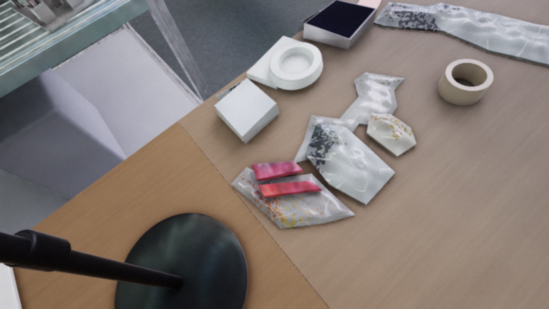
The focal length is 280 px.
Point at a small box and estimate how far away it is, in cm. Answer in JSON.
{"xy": [244, 110], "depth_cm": 51.0}
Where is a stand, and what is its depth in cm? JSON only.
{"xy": [206, 272], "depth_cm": 40.1}
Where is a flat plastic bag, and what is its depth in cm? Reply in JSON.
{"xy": [382, 94], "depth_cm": 51.7}
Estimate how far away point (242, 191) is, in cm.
47.0
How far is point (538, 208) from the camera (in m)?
0.395
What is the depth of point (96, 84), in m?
1.581
